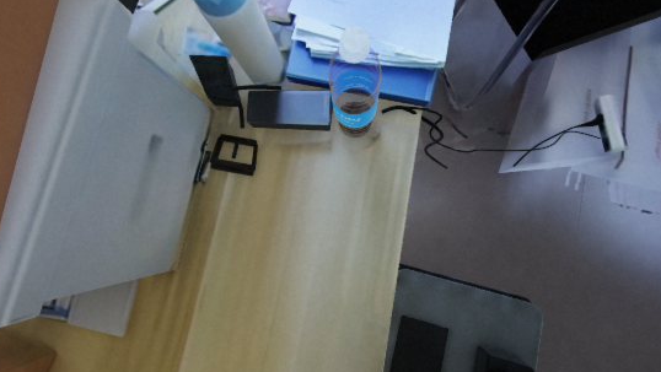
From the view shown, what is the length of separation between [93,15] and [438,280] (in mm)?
1011

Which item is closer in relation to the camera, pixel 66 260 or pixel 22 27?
pixel 22 27

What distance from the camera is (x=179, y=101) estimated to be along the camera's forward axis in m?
0.401

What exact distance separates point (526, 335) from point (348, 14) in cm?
103.4

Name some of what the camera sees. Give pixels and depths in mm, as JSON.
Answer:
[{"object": "clear bottle", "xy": [356, 103], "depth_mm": 327}, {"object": "white printer", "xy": [89, 101], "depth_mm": 274}, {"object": "black adapter", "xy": [209, 75], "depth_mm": 477}, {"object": "blue folder", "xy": [407, 90], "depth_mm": 448}]

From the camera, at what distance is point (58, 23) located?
263 millimetres

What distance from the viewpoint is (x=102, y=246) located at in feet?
1.057

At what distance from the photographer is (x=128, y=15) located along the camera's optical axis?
11.68 inches

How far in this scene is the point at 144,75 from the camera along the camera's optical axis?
33.3 centimetres

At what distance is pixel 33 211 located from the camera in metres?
0.247

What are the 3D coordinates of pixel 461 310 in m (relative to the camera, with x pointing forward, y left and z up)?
(0.917, -0.417, -0.391)

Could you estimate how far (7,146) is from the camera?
239 mm

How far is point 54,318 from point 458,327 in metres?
0.976

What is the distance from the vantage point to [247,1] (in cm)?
32.3

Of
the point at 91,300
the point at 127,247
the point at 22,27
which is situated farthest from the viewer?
the point at 91,300

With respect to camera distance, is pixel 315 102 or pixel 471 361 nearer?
pixel 315 102

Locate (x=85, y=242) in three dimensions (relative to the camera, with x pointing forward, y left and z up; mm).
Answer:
(301, 250, -57)

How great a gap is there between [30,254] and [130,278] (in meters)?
0.135
